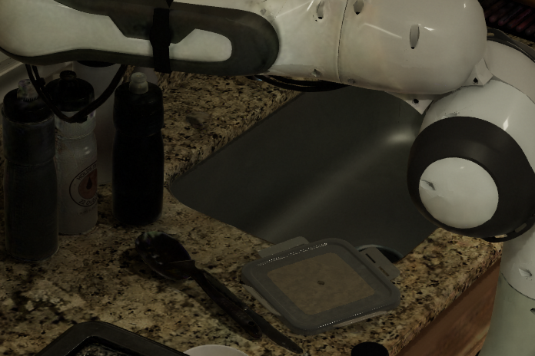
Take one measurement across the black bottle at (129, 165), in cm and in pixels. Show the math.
True size ≈ 7.3 cm
Edges: (111, 165), (164, 165)
Size in pixels = 164 - 111 = 53 px
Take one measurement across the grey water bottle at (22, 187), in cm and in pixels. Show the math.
True size ≈ 7.1 cm
Edges: (3, 188), (57, 187)
Size in pixels = √((57 - 3)² + (188 - 187)²) = 54 px
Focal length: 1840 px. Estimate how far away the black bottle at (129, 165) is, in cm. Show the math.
Distance from the camera = focal length · true size / size in pixels = 1840 · 7.3 / 53 = 253.4 cm
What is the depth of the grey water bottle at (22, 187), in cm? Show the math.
Distance from the camera = focal length · true size / size in pixels = 1840 · 7.1 / 54 = 241.9 cm
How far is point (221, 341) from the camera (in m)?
2.401
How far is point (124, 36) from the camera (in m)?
1.514
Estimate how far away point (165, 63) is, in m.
1.524
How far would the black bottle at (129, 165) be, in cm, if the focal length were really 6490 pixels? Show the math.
Distance from the camera = focal length · true size / size in pixels = 6490 · 7.3 / 53 = 893.9 cm
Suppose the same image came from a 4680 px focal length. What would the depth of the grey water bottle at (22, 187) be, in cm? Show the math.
Distance from the camera = focal length · true size / size in pixels = 4680 · 7.1 / 54 = 615.3 cm
